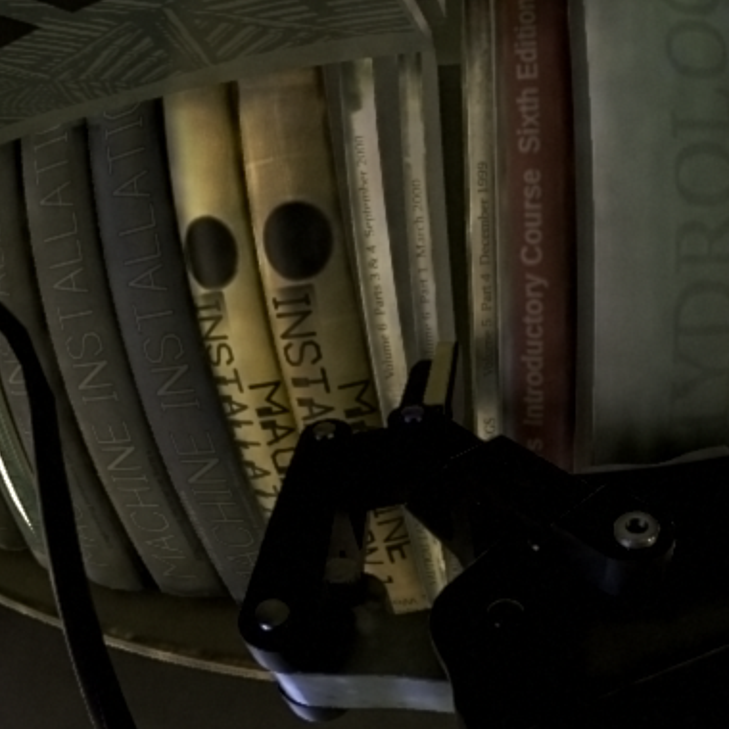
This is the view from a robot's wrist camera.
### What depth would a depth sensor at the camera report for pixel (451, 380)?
Around 0.124 m.

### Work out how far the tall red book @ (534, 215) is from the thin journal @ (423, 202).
roughly 0.046 m

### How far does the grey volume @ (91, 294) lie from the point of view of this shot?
I'd estimate 0.177 m.

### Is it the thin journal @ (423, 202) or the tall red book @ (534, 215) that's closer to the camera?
That would be the tall red book.

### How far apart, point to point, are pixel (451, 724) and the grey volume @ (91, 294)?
About 0.266 m apart.

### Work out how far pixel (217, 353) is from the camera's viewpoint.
Looks like 0.174 m.

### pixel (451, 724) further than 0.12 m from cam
Yes

